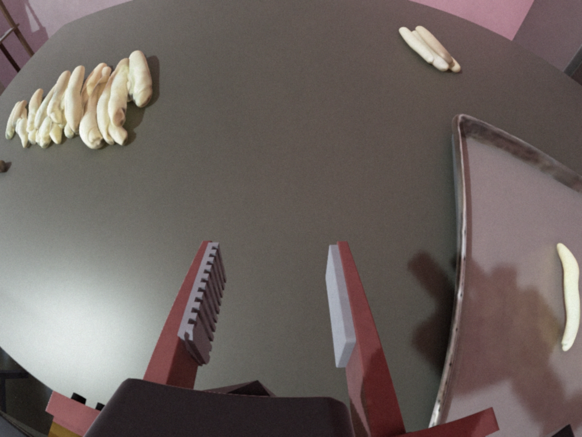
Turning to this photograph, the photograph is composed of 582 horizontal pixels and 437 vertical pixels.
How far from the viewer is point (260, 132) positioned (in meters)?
0.306

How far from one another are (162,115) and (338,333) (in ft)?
1.181

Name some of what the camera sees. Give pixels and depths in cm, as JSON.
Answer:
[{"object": "elongated cream strip", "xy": [87, 123], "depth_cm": 29.1}, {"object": "rounded cream stick", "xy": [446, 57], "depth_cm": 35.2}, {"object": "curved cream strip", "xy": [570, 298], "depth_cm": 19.0}]

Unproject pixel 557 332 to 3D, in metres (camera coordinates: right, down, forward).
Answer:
(0.352, 0.150, 0.201)

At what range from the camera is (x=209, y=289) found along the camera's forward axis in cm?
8.4

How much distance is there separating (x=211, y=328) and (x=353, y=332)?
0.048m

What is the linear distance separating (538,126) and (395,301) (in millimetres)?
478

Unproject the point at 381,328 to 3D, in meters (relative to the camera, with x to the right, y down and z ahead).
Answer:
(0.084, 0.102, 0.223)

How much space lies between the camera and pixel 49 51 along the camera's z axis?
0.479m

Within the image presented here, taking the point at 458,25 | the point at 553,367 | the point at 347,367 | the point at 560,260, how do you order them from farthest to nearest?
the point at 458,25
the point at 560,260
the point at 553,367
the point at 347,367

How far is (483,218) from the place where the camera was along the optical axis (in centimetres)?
26.1

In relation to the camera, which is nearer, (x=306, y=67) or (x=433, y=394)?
(x=433, y=394)

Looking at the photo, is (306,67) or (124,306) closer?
(124,306)

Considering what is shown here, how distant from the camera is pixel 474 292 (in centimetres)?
22.9

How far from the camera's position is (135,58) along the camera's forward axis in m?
0.344

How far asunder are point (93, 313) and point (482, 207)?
1.523ft

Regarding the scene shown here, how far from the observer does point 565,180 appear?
28.2 centimetres

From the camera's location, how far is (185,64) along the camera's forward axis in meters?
0.367
